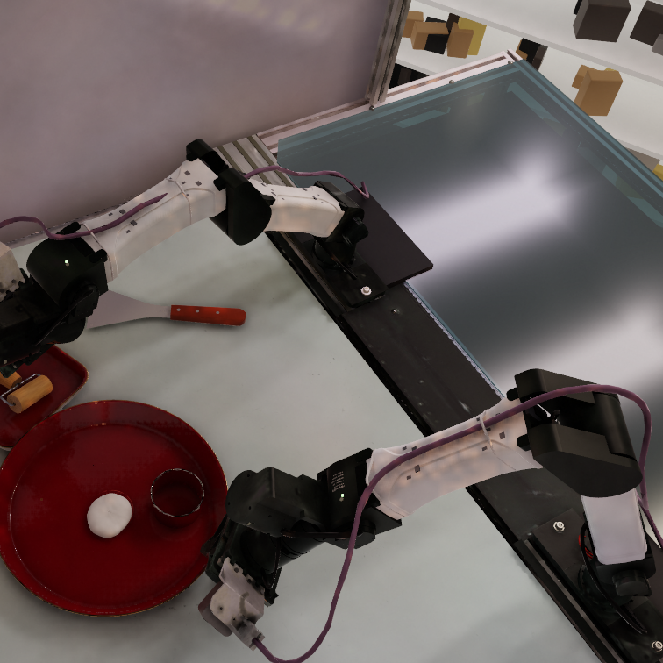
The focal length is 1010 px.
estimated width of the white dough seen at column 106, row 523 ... 0.05 meters
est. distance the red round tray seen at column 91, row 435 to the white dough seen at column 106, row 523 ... 0.14 meters
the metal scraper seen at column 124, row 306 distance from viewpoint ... 1.52 meters
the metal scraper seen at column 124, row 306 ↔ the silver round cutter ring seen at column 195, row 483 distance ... 0.32 meters
